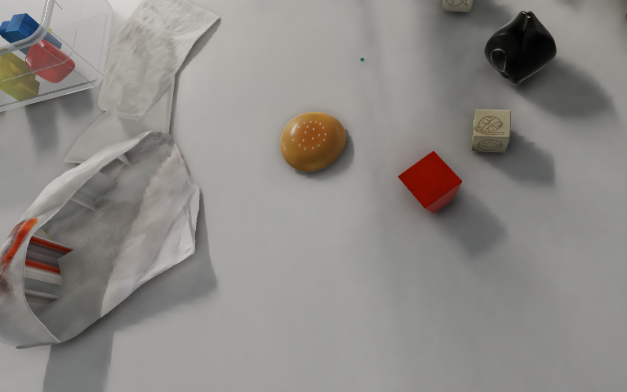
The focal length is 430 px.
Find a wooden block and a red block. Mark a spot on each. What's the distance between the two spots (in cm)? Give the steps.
Wooden block: pixel (487, 126), depth ≈ 38.8 cm
Red block: pixel (439, 184), depth ≈ 37.8 cm
Difference in the image plane ≈ 7.0 cm
Depth difference = 38.8 − 37.8 = 1.0 cm
Straight-line distance = √(difference in the image plane² + depth difference²) = √(7.0² + 1.0²) = 7.1 cm
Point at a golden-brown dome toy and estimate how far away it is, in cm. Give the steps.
Position in the image: (299, 150)
Opposite edges: (280, 141), (345, 141)
Span in pixels = 345 − 280 = 65 px
Actual span ≈ 7.1 cm
Depth = focal length × actual span / span in pixels = 430 × 7.1 / 65 = 47.0 cm
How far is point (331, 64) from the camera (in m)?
0.499
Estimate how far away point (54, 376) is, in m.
0.443
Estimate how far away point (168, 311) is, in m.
0.437
